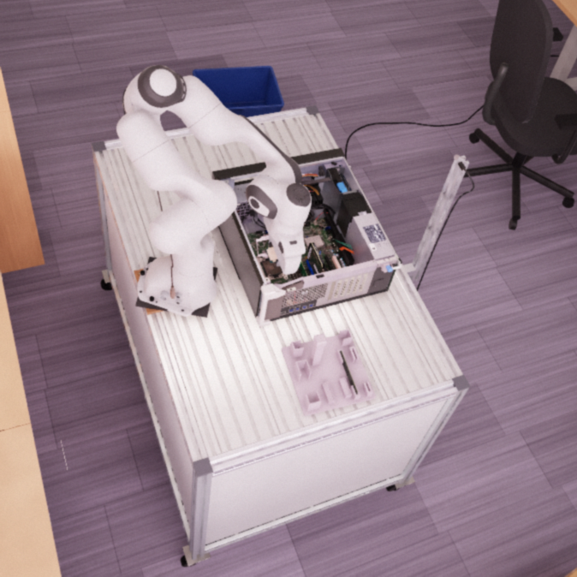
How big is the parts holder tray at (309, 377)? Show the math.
Real span ≈ 21.5 cm
Opposite edges: (315, 335), (340, 407)
Span in the image = √((340 - 315)² + (407 - 335)²) = 76 px
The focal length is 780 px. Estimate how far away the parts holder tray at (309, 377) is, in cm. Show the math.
Distance = focal length × real span / span in the image = 780 × 21.5 / 76 = 220.7 cm
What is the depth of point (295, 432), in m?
2.047
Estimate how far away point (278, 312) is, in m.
2.214
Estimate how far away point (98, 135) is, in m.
3.716
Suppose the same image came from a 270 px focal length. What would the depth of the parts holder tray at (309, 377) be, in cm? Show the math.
Distance = focal length × real span / span in the image = 270 × 21.5 / 76 = 76.4 cm
